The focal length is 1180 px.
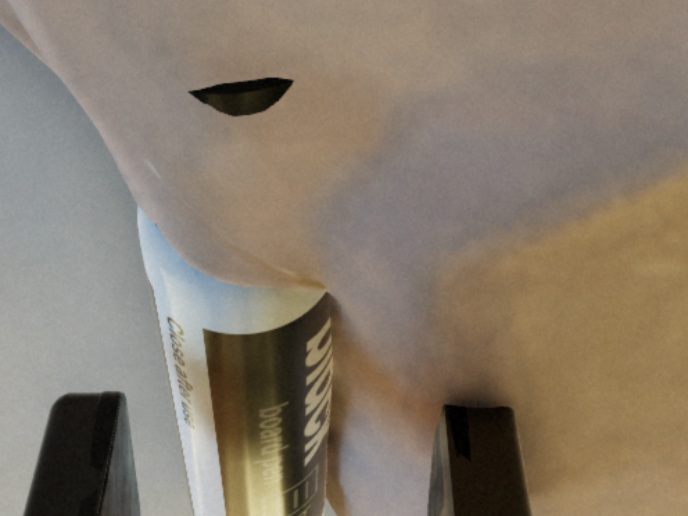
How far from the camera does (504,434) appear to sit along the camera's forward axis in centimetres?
10.0

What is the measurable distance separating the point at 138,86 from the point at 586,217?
0.032 meters

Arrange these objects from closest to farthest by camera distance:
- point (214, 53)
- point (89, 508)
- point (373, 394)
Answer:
point (214, 53) < point (89, 508) < point (373, 394)

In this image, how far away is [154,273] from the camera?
0.097 metres

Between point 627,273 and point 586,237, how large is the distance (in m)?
0.012

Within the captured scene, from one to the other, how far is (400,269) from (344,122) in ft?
0.051

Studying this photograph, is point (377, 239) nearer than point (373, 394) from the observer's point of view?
Yes

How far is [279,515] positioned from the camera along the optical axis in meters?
0.140

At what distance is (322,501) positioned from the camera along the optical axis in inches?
6.00

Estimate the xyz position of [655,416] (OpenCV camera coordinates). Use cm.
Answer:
(3.1, 1.6, 11.7)

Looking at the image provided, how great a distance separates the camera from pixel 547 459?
0.372 feet

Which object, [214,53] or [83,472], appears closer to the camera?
[214,53]

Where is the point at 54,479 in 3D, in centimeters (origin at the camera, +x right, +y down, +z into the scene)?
(-2.3, 1.8, 9.5)

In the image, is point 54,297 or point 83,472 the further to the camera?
point 54,297

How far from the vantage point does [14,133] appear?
107 mm

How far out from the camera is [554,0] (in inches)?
2.46

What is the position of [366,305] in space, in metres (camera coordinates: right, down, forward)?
(0.002, 0.004, 0.093)

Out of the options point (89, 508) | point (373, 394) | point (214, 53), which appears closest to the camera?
point (214, 53)

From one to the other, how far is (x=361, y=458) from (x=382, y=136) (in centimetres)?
6.3

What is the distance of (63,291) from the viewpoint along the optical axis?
129 mm

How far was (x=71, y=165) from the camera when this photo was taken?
0.112 metres

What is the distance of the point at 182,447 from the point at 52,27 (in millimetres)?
74

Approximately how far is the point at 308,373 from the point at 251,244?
0.029 m
